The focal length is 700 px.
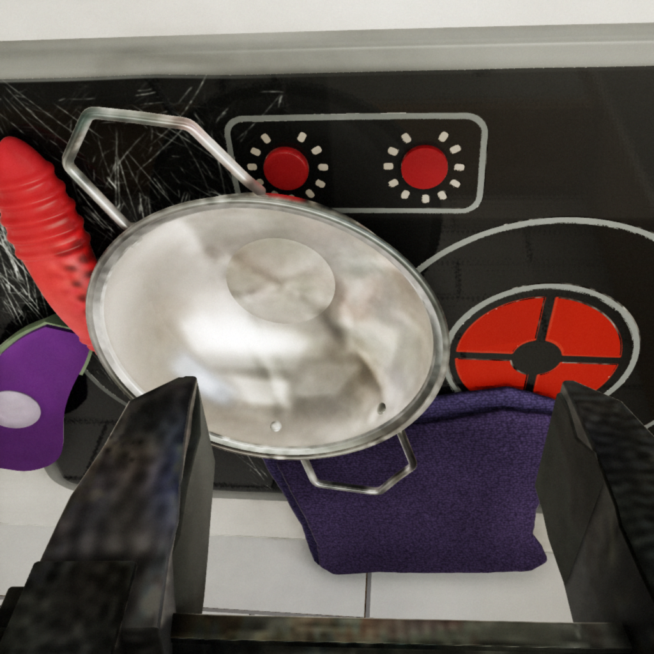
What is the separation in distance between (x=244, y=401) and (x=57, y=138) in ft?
0.316

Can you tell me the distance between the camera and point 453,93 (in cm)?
16.8

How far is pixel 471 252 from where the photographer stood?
0.199m

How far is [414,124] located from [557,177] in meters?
0.040

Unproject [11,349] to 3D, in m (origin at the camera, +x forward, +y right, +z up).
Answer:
(0.227, -0.103, -0.007)

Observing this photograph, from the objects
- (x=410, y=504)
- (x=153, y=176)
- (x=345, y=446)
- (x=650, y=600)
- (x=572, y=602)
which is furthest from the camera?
(x=410, y=504)

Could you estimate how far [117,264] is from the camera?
178 mm

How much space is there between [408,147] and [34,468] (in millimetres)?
187

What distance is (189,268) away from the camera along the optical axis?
0.206 meters

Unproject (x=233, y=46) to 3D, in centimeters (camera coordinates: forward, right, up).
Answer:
(16.5, -2.2, 6.7)

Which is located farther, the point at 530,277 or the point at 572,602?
the point at 530,277

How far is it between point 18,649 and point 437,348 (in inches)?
5.15

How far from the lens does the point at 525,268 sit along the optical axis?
0.201m

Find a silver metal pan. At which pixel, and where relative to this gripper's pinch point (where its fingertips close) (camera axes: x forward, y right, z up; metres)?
[306,324], offset (0.102, -0.014, 0.019)

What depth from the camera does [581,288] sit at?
205mm

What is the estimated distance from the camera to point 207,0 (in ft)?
0.533

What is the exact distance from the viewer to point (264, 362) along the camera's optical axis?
0.228 meters

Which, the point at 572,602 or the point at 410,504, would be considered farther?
the point at 410,504
